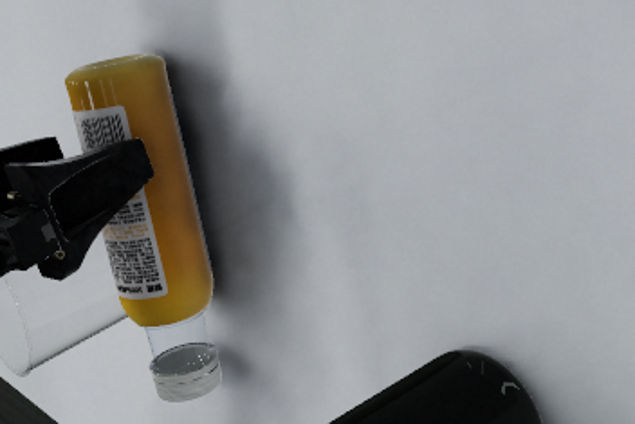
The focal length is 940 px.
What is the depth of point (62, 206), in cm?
43.1
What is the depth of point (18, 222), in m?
0.39
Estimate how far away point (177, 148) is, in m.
0.50
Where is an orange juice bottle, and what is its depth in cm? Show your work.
Pixel: (152, 251)
Opposite edges: (111, 59), (189, 371)
Span in the image = sqrt((189 - 111)**2 + (371 - 59)**2) = 322 px
Real span ~ 17.7 cm
Depth = focal length * real span / span in the image = 940 * 17.7 / 322 = 51.7 cm
